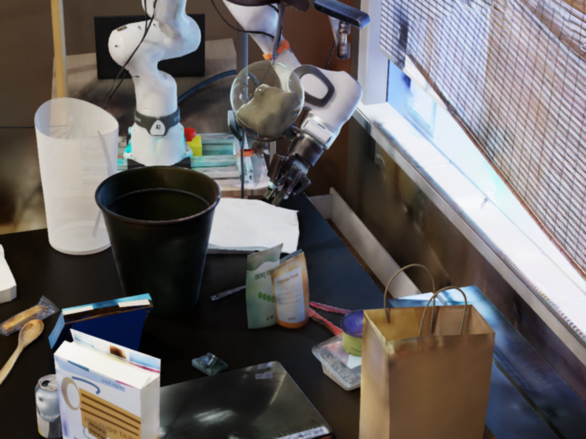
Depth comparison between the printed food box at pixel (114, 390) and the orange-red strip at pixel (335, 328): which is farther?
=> the orange-red strip
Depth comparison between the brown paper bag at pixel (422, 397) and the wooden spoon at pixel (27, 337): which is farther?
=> the wooden spoon
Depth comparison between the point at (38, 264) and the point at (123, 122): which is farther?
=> the point at (123, 122)
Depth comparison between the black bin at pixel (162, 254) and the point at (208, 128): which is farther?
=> the point at (208, 128)
